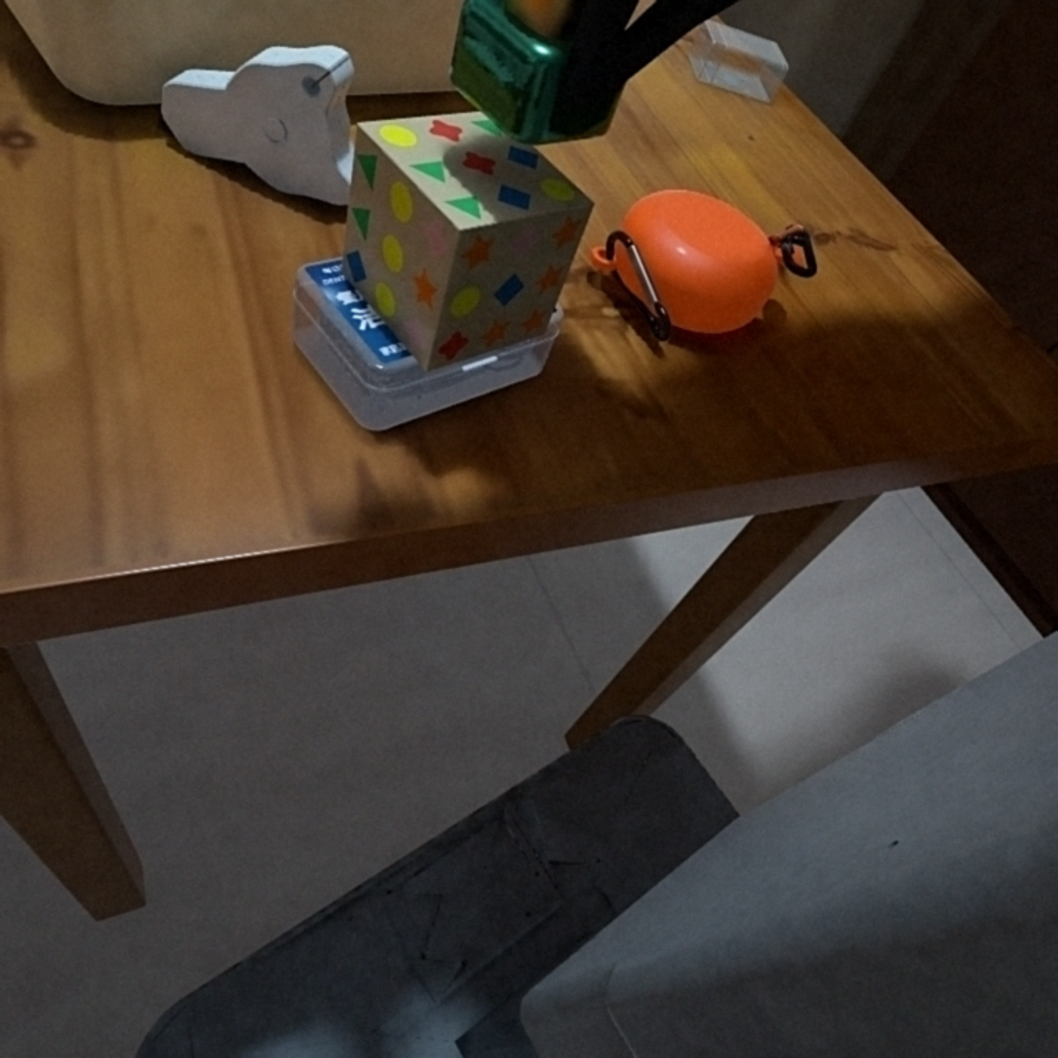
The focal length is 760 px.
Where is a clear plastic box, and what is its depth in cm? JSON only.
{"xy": [755, 61], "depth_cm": 55.2}
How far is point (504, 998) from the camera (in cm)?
55.8
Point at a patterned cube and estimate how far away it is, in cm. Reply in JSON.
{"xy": [477, 243], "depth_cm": 22.1}
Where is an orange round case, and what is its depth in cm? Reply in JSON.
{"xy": [661, 269], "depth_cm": 34.0}
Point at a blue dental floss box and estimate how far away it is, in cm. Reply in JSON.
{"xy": [360, 349], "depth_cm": 25.2}
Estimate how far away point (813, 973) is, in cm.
14.6
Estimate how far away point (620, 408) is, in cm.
32.0
